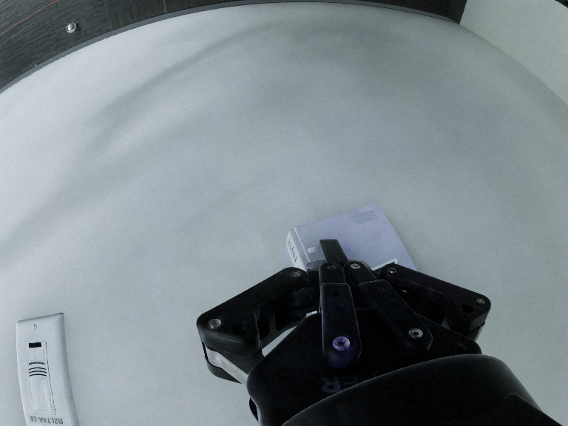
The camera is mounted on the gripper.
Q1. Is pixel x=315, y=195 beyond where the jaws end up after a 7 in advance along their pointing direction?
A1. No

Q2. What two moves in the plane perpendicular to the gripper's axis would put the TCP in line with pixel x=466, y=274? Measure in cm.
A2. 14.2 cm to the right, 3.8 cm down

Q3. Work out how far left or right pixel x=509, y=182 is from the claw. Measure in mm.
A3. 289 mm to the right

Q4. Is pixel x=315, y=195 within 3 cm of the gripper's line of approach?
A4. Yes

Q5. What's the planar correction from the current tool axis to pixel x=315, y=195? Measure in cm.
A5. 0.2 cm to the right, 2.0 cm up

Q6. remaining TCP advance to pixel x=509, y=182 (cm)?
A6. 11.1 cm

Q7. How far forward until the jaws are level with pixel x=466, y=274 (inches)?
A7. 0.6 in

